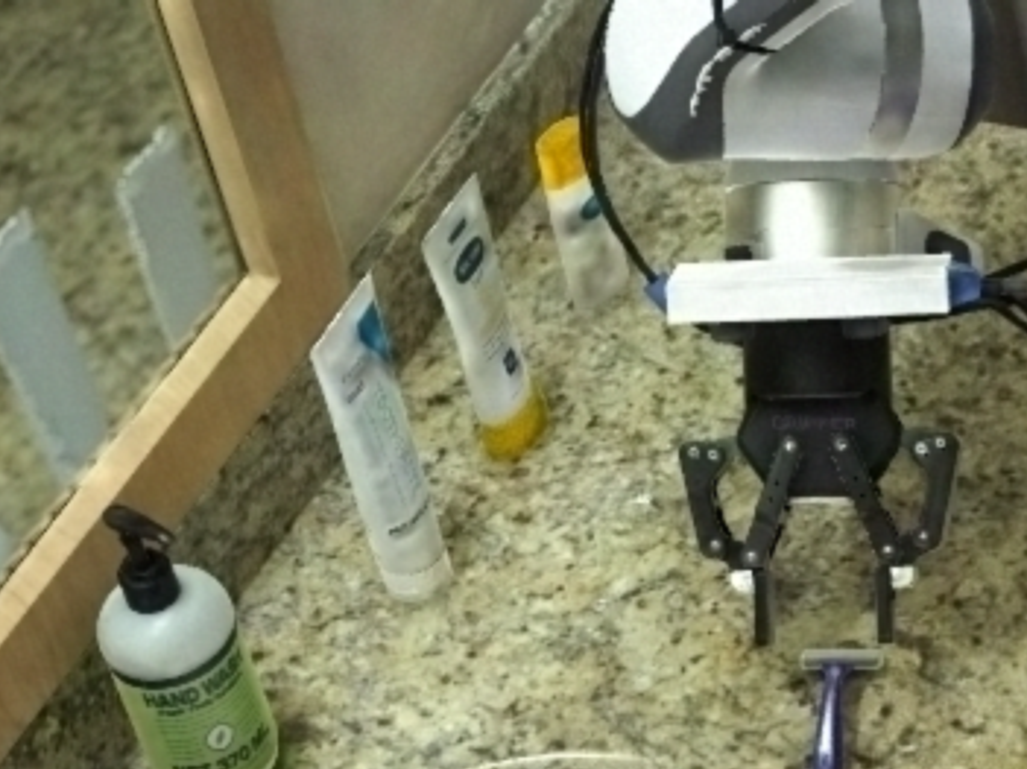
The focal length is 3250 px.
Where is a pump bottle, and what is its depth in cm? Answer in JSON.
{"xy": [182, 723], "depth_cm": 160.6}
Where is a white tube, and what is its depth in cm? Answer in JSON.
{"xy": [481, 296], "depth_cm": 174.5}
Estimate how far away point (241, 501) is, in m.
1.74
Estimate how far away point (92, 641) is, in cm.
164.5
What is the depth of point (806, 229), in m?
1.58
